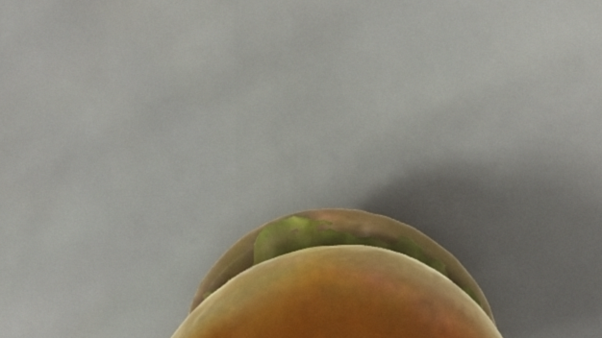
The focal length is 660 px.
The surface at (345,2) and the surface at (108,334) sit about fourteen centimetres from each other.
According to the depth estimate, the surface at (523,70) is twenty centimetres from the camera.
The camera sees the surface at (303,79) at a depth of twenty-one centimetres.
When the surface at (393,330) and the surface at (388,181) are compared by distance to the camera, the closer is the surface at (393,330).
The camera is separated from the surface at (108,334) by twenty-three centimetres.
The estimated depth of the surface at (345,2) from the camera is twenty centimetres.
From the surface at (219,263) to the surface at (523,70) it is eleven centimetres.
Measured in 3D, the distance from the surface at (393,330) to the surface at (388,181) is ten centimetres.
